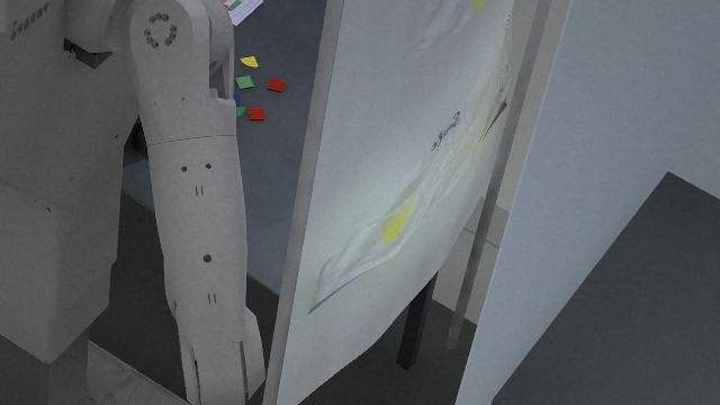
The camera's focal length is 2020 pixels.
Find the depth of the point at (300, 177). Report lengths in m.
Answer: 2.70
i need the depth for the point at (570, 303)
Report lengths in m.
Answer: 3.13
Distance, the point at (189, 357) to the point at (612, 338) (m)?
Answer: 0.81
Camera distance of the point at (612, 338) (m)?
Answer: 3.09
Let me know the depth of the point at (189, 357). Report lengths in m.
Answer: 2.55
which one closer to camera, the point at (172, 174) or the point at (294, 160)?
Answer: point at (172, 174)
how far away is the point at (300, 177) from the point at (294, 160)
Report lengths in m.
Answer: 0.55
